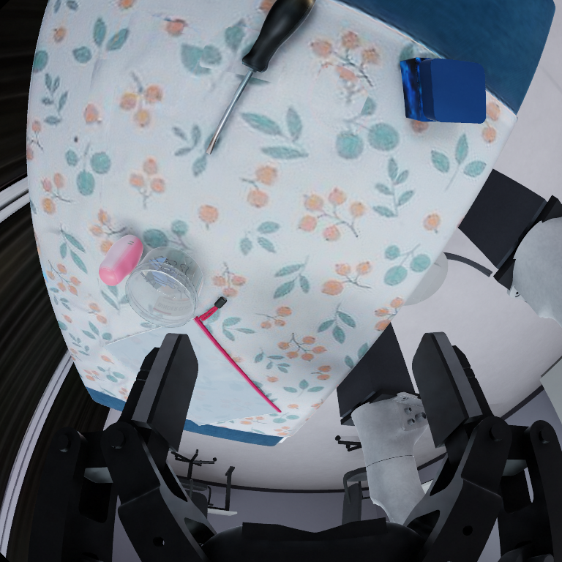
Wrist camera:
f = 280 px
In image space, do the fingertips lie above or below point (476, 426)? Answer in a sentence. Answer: The fingertips appear above point (476, 426) in the image.
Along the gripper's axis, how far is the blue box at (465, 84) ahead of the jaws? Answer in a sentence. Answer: Ignoring sideways offset, the blue box at (465, 84) is ahead of the fingertips along the tool axis by 15.9 centimetres.
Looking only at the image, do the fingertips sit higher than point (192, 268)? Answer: Nope.
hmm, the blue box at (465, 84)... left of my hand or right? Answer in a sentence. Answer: Measured against the claw, the blue box at (465, 84) lies right.
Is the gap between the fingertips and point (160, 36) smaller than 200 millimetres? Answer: nope
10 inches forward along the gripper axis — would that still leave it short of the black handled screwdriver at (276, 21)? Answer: nope
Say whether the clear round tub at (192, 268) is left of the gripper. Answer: yep
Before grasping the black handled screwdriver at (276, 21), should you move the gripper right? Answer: nope
